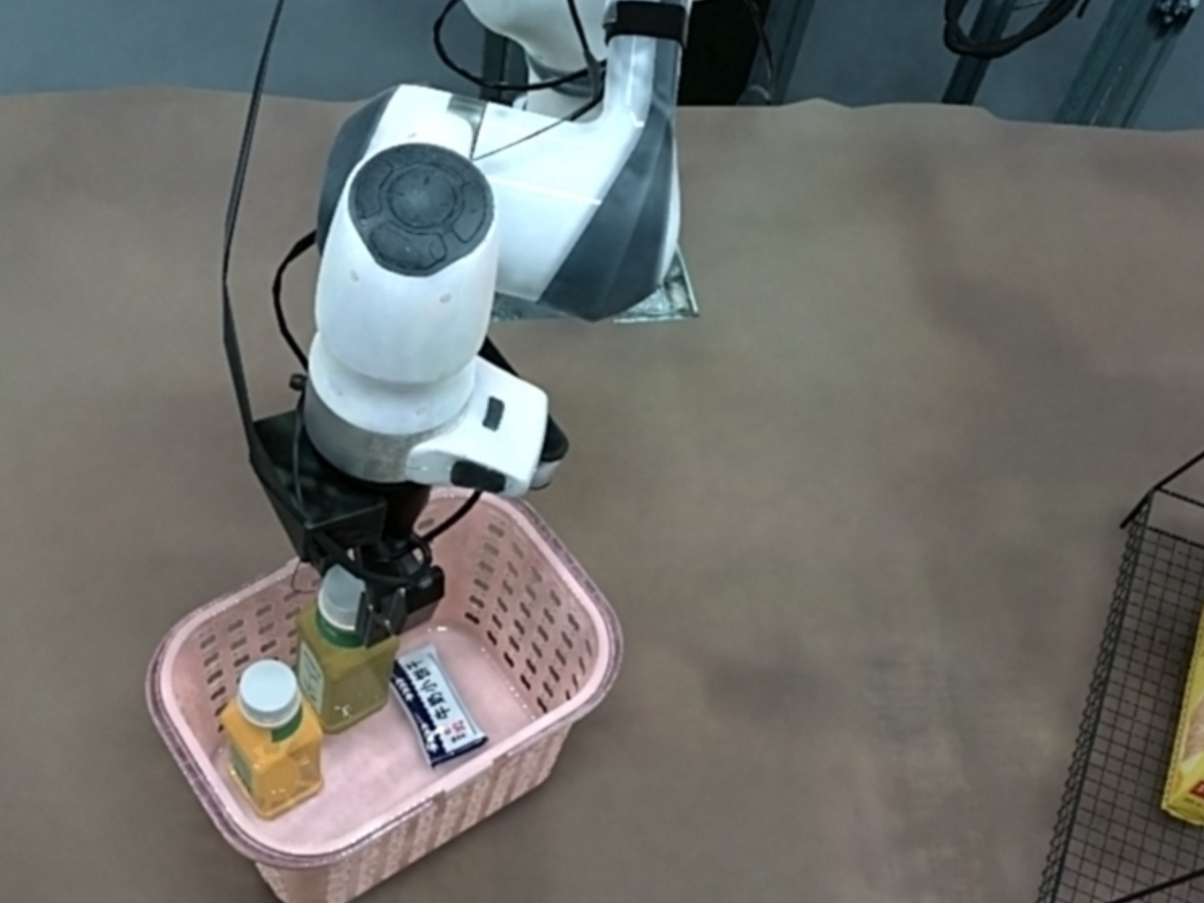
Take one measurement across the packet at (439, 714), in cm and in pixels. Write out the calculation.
Physical size ≈ 8.8 cm
Edges: (410, 654), (460, 755)
Size in the image = √((460 − 410)² + (755 − 654)²) = 113 px
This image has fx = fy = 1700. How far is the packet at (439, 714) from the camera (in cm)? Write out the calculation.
Distance = focal length × physical size ÷ size in the image = 1700 × 8.8 ÷ 113 = 132.4 cm
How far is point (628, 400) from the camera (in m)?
1.450
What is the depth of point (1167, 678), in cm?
131.4
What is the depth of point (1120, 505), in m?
1.401
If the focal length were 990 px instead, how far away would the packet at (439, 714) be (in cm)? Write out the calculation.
Distance = focal length × physical size ÷ size in the image = 990 × 8.8 ÷ 113 = 77.1 cm
